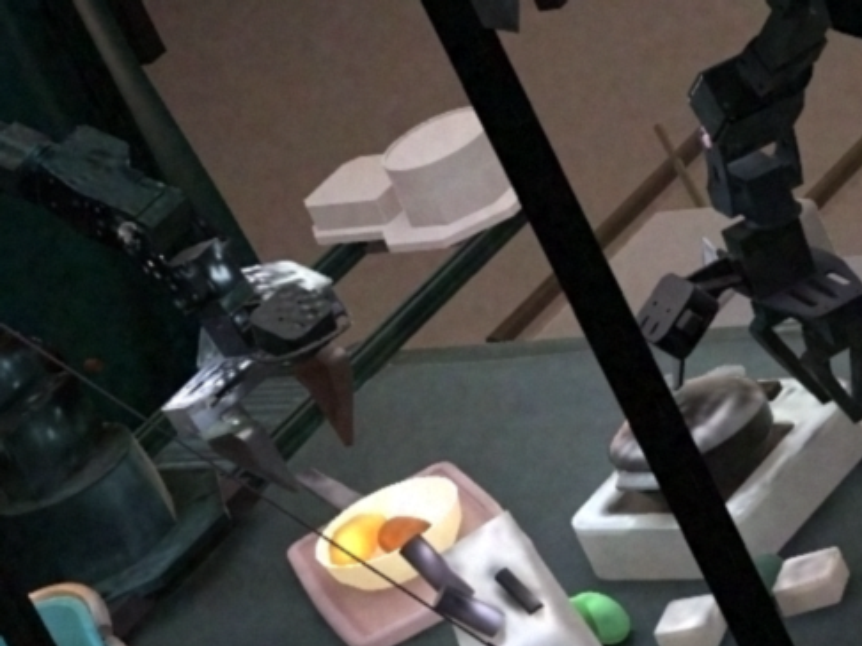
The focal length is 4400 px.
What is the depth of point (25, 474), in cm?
331.6
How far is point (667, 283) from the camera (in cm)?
290.3
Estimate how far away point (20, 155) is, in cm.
314.9
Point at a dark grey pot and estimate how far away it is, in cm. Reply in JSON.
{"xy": [735, 455], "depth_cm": 300.2}
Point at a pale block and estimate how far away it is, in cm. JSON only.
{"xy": [816, 590], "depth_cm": 290.4}
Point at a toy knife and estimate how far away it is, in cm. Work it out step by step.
Pixel: (454, 606)
Opposite edges: (436, 594), (500, 626)
Span in pixels = sqrt((500 - 436)**2 + (626 - 594)**2) = 72 px
Actual span ~ 4.6 cm
Depth = focal length * actual span / span in pixels = 4400 * 4.6 / 72 = 281.1 cm
